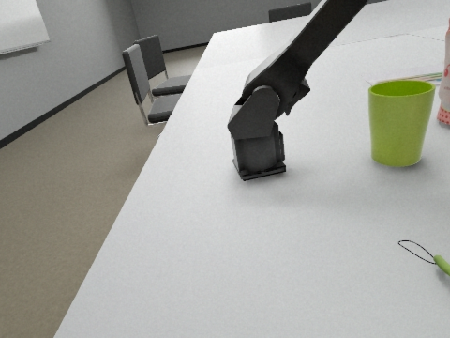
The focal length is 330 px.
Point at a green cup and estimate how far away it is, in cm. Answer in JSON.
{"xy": [409, 115], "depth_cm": 37.3}
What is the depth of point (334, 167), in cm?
44.0
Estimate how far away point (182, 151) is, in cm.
58.5
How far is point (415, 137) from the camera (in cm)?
38.9
